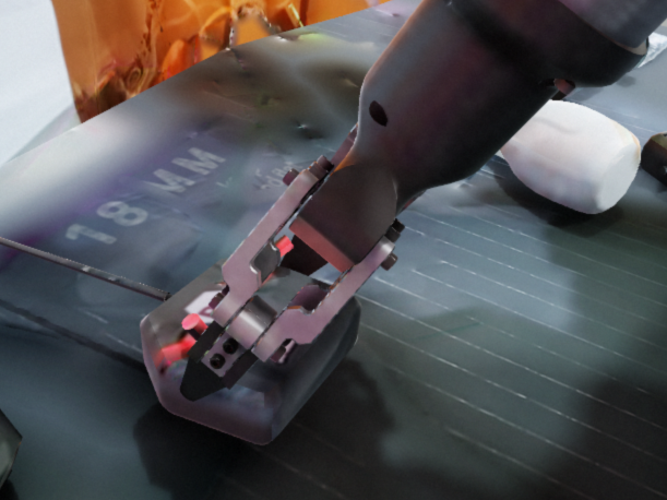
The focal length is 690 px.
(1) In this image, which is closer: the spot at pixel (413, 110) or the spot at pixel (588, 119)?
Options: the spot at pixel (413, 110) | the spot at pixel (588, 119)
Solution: the spot at pixel (413, 110)
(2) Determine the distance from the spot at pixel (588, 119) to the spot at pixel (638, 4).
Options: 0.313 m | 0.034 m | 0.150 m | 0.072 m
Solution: 0.313 m
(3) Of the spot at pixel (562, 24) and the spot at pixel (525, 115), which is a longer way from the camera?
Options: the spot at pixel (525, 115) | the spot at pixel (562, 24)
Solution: the spot at pixel (525, 115)
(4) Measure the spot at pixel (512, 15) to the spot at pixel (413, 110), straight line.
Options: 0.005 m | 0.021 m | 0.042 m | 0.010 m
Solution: 0.042 m
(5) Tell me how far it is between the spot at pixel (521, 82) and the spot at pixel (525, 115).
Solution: 0.015 m.
